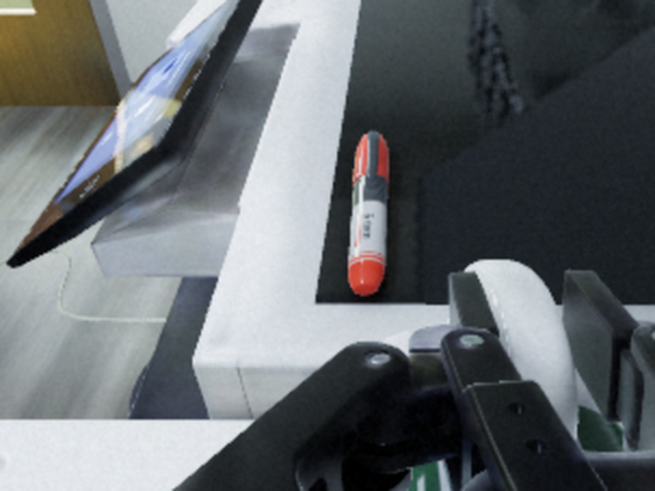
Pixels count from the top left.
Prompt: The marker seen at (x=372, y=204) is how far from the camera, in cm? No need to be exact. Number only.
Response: 36

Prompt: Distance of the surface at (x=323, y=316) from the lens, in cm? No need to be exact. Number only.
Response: 33

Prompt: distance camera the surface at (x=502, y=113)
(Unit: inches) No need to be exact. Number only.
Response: 18

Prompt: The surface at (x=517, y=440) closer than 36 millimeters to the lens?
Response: No

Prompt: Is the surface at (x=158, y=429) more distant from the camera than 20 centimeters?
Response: Yes

